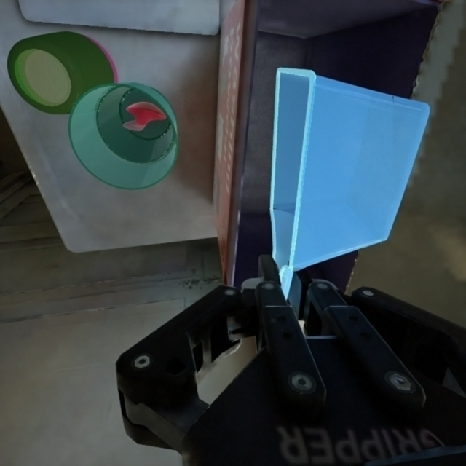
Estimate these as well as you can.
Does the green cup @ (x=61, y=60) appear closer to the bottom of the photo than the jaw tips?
no
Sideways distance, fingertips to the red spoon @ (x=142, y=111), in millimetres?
left: 107 millimetres
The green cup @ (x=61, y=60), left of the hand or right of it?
left
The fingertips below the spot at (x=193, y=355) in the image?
no
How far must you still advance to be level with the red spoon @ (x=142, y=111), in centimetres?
11.7 centimetres
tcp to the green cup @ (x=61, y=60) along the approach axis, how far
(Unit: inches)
4.2 inches
